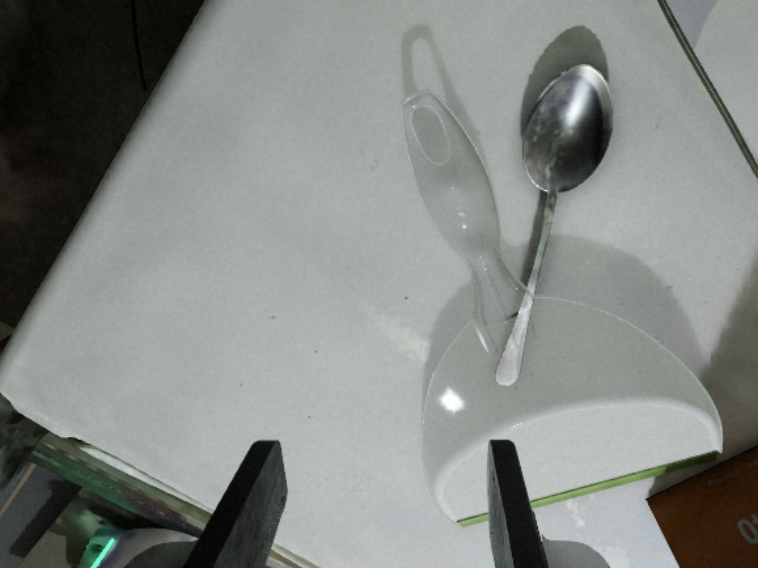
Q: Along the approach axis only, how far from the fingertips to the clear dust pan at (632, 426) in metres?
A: 0.09 meters.
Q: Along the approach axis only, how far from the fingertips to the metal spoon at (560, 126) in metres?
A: 0.12 meters.
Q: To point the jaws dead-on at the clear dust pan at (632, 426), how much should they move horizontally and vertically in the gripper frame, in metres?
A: 0.12 meters right, 0.06 meters down.
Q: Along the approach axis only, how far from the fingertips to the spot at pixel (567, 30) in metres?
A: 0.12 meters.
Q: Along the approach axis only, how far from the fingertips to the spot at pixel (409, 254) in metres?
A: 0.13 meters.
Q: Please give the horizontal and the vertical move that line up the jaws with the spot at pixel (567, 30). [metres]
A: 0.07 meters right, 0.13 meters up.
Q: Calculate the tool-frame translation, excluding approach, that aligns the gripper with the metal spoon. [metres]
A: 0.08 meters right, 0.09 meters up.
